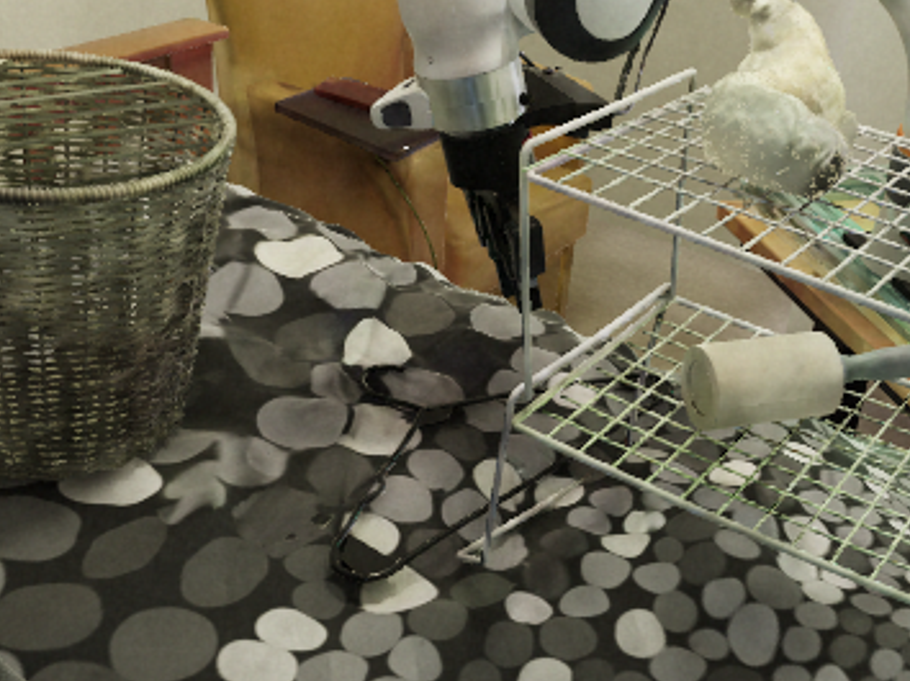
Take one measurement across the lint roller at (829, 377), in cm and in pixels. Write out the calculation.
Real size ≈ 5.6 cm
Endpoints: (824, 334), (833, 410)
Apparent size = √((833 - 824)² + (410 - 334)²) = 77 px
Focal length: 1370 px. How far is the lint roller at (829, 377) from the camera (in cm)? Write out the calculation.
Depth = focal length · real size / apparent size = 1370 · 5.6 / 77 = 99.6 cm
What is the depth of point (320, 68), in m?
2.55
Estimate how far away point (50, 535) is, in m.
1.02
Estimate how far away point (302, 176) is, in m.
2.39
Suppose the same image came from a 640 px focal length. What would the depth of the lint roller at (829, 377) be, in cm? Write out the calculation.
Depth = focal length · real size / apparent size = 640 · 5.6 / 77 = 46.5 cm
